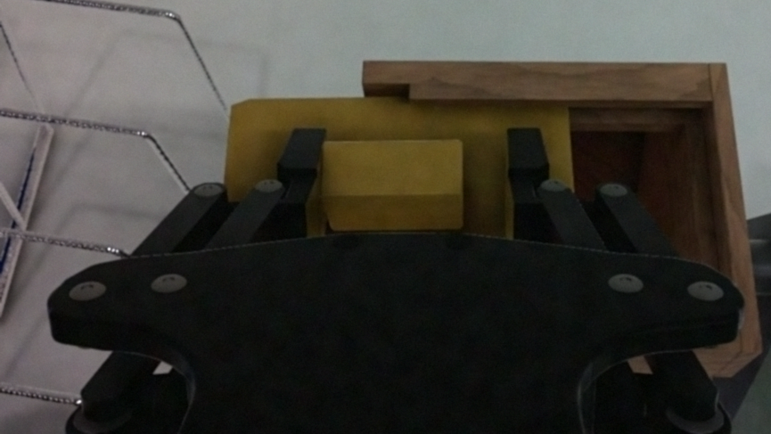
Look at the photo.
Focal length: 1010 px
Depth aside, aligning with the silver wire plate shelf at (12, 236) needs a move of 10.7 centimetres to the left and 4.1 centimetres down.
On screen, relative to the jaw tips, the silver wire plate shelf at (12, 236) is lower.
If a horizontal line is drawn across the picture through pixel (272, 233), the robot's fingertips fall above it.
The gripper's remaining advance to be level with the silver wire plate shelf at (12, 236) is 5.5 centimetres.
